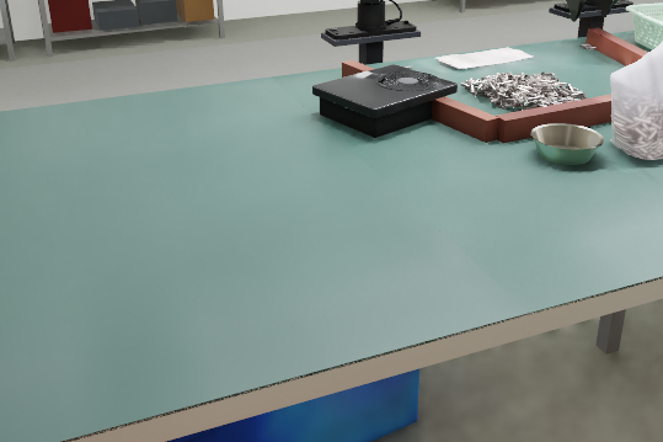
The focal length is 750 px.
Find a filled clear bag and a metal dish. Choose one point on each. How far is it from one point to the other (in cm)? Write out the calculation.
Filled clear bag: at (653, 129), depth ≈ 104.7 cm
Metal dish: at (575, 139), depth ≈ 111.4 cm
Gap across the image ≈ 8.9 cm
Depth gap = 111.4 - 104.7 = 6.7 cm
Straight-line distance = √(gap across the image² + depth gap²) = √(8.9² + 6.7²) = 11.1 cm
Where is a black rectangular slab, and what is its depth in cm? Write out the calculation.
Position in the image: (372, 99)
Opposite edges: (323, 116), (454, 82)
Span in pixels = √((454 - 323)² + (116 - 82)²) = 135 px
True span ≈ 22.2 cm
Depth = focal length × true span / span in pixels = 750 × 22.2 / 135 = 123.3 cm
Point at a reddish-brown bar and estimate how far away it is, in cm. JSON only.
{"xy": [611, 48], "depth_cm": 153.9}
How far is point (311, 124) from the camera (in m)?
1.211
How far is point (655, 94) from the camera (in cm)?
105.1
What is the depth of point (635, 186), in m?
0.994
